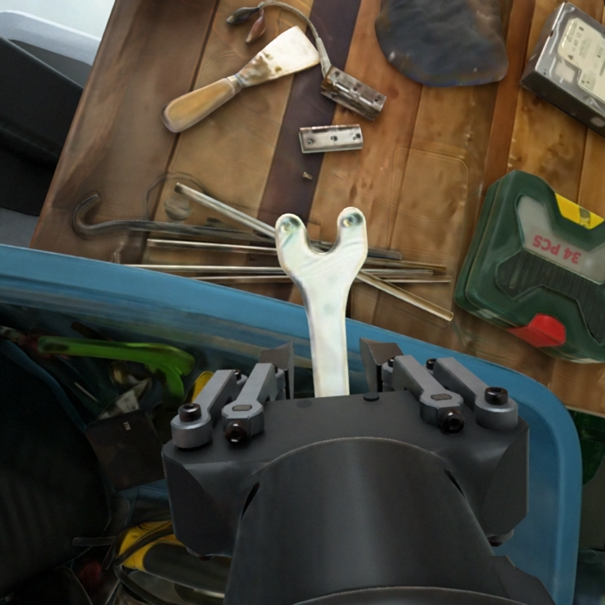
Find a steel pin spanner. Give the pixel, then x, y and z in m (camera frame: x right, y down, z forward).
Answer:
[329, 292], at (0.014, -0.005, 0.238)

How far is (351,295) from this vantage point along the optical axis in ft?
1.502

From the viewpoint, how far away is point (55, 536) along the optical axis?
0.552 meters

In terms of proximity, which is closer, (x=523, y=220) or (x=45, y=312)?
(x=523, y=220)

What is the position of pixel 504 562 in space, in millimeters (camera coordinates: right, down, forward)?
(30, 38, 70)

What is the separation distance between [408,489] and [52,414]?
0.636 meters

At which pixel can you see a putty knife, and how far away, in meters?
(270, 62), 0.476 meters

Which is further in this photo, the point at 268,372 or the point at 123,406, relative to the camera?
the point at 123,406

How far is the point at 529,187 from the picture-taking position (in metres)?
0.477

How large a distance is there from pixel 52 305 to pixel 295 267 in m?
0.215

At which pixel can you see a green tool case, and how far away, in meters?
(539,271), 0.473 meters

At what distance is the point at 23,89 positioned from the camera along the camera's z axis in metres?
0.736

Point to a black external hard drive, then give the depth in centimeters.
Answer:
(123,446), 63.5 centimeters

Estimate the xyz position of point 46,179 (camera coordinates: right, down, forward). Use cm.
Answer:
(-45.9, -22.0, 85.8)

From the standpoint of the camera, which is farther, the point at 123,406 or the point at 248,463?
the point at 123,406

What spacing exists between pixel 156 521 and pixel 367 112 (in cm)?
52.2

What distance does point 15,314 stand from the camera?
64.9cm

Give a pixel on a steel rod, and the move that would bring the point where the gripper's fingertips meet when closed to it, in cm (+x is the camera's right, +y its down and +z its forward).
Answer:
[256,251], offset (-5.5, -6.9, 20.6)

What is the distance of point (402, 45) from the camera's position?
1.632 ft

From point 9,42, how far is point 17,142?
0.143 metres

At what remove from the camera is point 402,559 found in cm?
6.2

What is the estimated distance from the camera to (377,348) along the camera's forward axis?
0.638 feet
